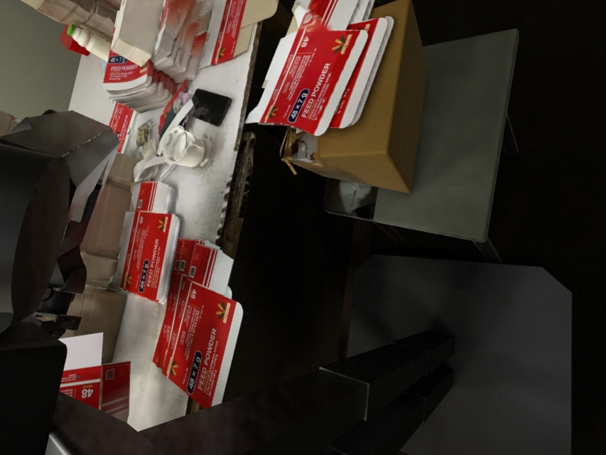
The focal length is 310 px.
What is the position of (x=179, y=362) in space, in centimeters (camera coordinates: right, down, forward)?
(-27.7, 30.2, 68.0)

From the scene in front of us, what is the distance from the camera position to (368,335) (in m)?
1.101

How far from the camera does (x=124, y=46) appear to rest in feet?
2.546

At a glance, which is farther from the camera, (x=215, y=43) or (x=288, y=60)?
(x=215, y=43)

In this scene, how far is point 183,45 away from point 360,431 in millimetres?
968

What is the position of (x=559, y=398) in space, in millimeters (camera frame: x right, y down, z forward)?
(642, 429, 812)

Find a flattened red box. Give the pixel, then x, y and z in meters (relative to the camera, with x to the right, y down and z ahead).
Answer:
(216,319), at (-0.182, 0.193, 0.643)

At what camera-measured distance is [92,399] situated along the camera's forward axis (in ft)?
1.718

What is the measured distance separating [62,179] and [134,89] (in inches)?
31.37

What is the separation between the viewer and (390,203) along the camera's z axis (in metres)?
0.739

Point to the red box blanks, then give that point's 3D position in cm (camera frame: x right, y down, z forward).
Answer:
(311,65), at (1.7, -34.1, 65.5)

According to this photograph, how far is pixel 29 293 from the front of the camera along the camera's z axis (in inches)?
8.25

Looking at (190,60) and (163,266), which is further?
(190,60)

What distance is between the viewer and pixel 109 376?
55.6 cm

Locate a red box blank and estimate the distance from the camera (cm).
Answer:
(143, 242), 84.1 cm

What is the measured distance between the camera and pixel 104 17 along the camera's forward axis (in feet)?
3.573

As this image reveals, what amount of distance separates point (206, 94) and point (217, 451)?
82.4 cm

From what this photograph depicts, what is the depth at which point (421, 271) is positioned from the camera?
1.046m

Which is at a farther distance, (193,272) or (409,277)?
(409,277)

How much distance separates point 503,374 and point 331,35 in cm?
96.7
